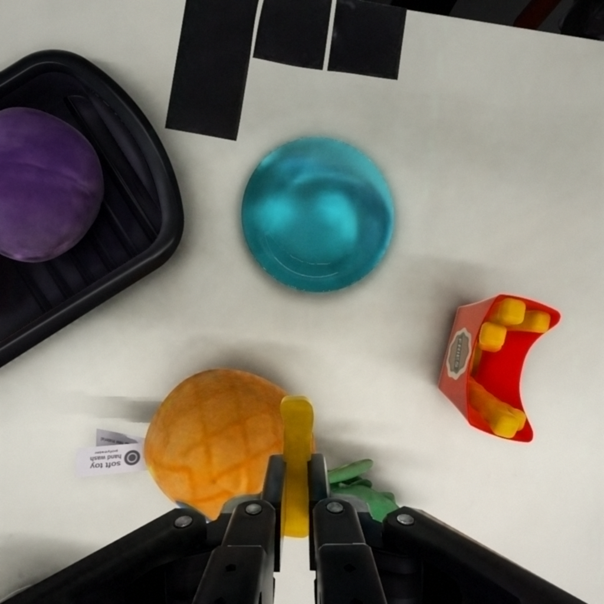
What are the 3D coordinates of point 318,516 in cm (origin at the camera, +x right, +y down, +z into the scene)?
(0.5, 5.8, 10.7)

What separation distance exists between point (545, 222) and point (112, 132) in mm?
298

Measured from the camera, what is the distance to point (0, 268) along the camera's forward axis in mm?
272

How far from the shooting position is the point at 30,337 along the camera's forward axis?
0.245 metres

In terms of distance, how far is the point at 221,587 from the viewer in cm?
7.7

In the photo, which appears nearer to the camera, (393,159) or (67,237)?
(67,237)

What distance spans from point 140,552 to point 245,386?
0.129 metres

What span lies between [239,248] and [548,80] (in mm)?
248

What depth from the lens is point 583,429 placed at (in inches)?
11.21

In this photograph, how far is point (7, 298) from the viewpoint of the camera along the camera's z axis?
272 mm

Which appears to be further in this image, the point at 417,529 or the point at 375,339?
the point at 375,339

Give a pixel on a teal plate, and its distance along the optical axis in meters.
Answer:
(327, 199), 0.276 meters

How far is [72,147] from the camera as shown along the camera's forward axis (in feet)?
0.742

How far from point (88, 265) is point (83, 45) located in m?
0.151

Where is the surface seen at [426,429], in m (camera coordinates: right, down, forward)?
(0.088, 0.090, 0.282)

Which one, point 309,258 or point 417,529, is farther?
point 309,258

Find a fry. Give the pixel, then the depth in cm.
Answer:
(484, 407), 22.1 cm

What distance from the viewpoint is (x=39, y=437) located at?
276mm

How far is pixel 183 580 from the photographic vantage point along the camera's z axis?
0.101 meters
